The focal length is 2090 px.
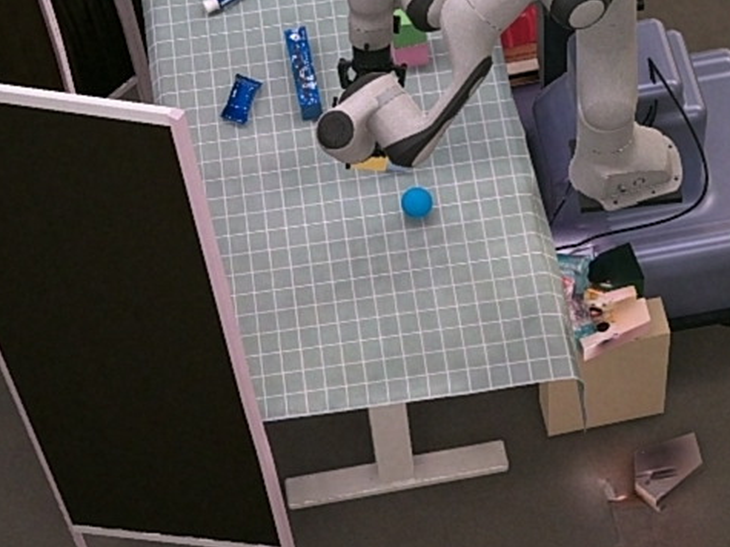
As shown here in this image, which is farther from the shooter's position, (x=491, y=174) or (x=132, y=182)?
(x=491, y=174)

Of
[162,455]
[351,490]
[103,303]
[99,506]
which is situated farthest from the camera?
[351,490]

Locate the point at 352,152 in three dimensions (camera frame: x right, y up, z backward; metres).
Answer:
(-0.022, 0.214, -3.705)

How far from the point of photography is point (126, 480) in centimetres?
421.0

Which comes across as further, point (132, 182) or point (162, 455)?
point (162, 455)

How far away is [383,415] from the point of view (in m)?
4.395

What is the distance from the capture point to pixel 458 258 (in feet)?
13.533

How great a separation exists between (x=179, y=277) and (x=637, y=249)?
4.440 ft

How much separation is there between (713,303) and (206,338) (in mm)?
1440

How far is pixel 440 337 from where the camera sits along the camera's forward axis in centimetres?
403.1

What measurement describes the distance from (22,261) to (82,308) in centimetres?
15.0

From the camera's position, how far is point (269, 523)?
13.917ft

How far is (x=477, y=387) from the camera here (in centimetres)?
397.3

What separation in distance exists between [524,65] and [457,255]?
2.611 feet

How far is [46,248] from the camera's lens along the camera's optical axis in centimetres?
350.7

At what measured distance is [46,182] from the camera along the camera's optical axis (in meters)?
3.328

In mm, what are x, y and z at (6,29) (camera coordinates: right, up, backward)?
(-631, 429, -3665)
